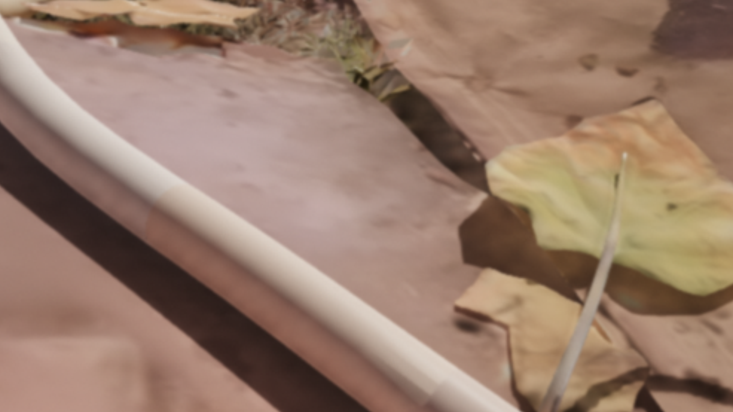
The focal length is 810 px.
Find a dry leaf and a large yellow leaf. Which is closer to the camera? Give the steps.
Dry leaf: at (152, 15), depth ≈ 49.5 cm
Large yellow leaf: at (663, 225), depth ≈ 37.0 cm
Depths: 37.0 < 49.5
Closer: large yellow leaf
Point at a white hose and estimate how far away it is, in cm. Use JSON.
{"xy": [391, 363], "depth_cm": 25.5}
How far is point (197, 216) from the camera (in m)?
0.295
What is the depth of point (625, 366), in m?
0.309
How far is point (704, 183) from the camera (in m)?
0.405
